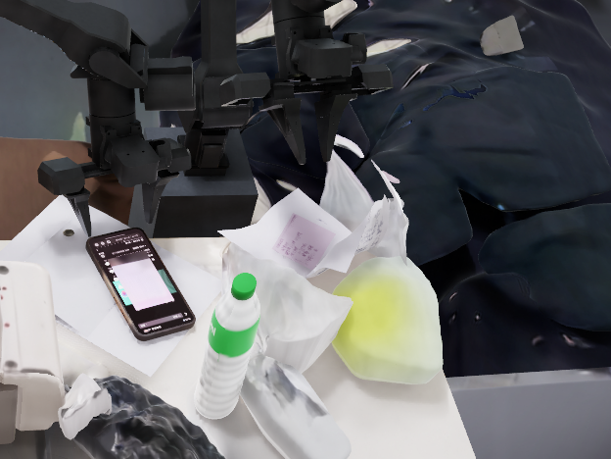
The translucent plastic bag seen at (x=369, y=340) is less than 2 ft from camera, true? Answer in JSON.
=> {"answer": false}
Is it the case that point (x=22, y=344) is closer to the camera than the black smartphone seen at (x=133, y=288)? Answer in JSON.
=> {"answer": true}
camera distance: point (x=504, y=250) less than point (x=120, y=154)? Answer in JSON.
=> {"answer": false}
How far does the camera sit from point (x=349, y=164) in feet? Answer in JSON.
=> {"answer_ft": 8.0}
